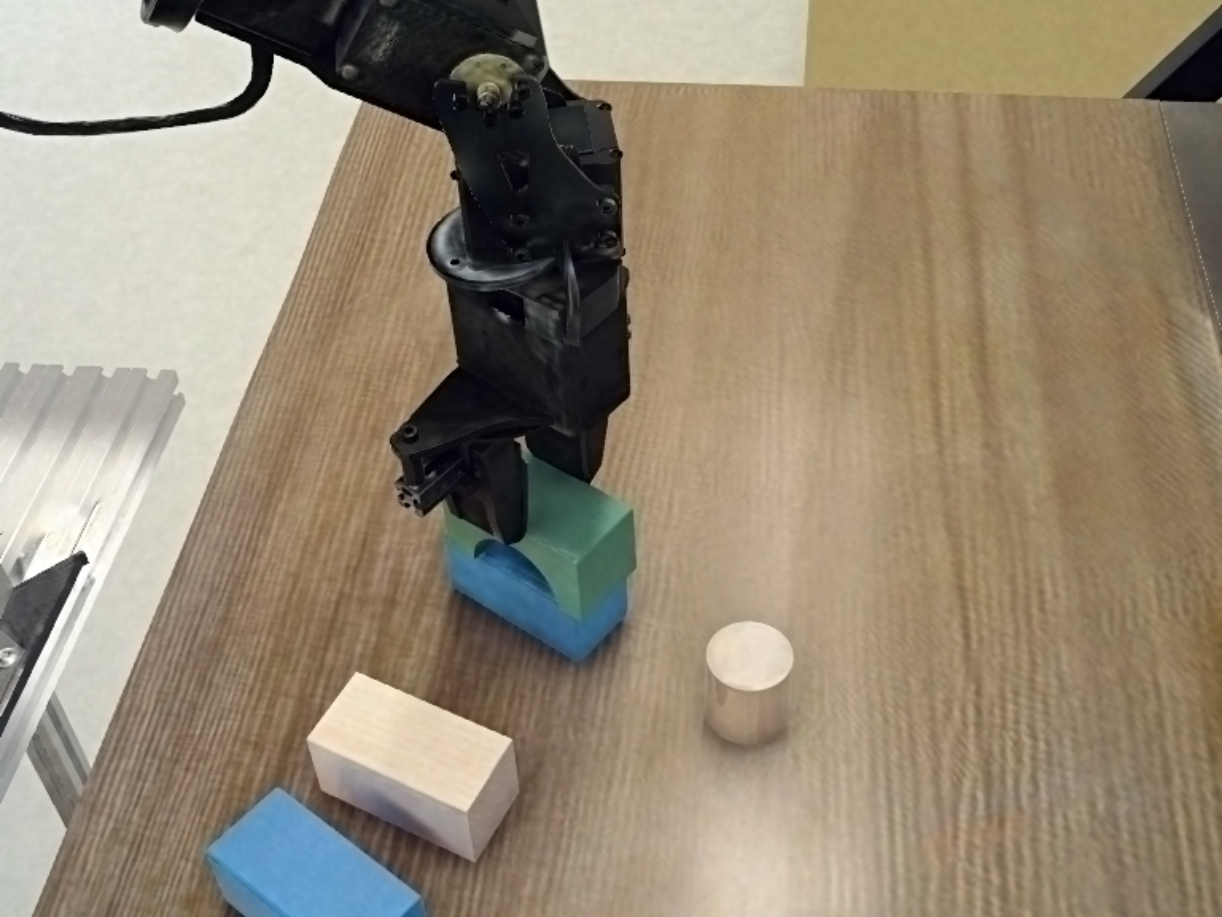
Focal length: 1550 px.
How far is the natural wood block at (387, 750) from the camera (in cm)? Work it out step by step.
True size: about 6.6 cm
Endpoints: (320, 719), (509, 808)
Size in pixels = sqrt((509 - 320)^2 + (808 - 719)^2) = 209 px
Depth = focal length * true size / size in pixels = 1550 * 6.6 / 209 = 48.9 cm
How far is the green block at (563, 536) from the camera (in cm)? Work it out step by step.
True size: about 3.4 cm
Endpoints: (543, 574), (591, 485)
Size in pixels = sqrt((591 - 543)^2 + (574 - 485)^2) = 101 px
Depth = focal length * true size / size in pixels = 1550 * 3.4 / 101 = 52.2 cm
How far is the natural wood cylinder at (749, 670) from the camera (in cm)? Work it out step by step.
True size: about 4.1 cm
Endpoints: (749, 620), (749, 744)
Size in pixels = 744 - 620 = 124 px
Depth = focal length * true size / size in pixels = 1550 * 4.1 / 124 = 51.2 cm
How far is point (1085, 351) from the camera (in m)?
0.649
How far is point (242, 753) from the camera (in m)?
0.520
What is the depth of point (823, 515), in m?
0.588
